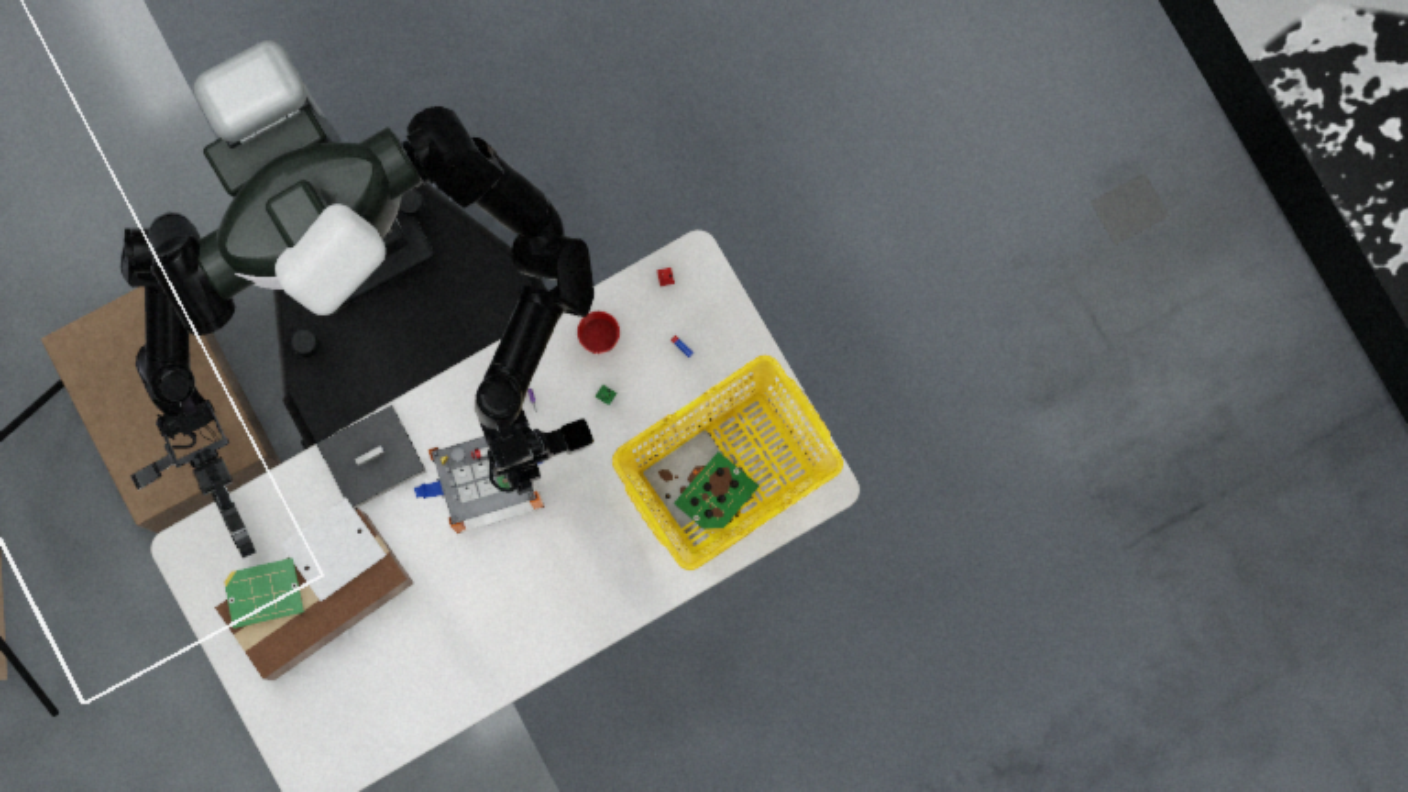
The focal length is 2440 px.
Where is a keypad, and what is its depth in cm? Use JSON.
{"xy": [457, 451], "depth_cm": 437.7}
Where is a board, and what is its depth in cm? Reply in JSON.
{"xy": [732, 490], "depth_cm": 451.0}
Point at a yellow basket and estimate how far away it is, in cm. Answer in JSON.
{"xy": [697, 554], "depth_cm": 444.9}
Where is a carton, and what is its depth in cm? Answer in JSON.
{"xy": [319, 618], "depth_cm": 436.3}
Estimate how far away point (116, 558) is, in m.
5.167
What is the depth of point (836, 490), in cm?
452.5
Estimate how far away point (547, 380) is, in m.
4.548
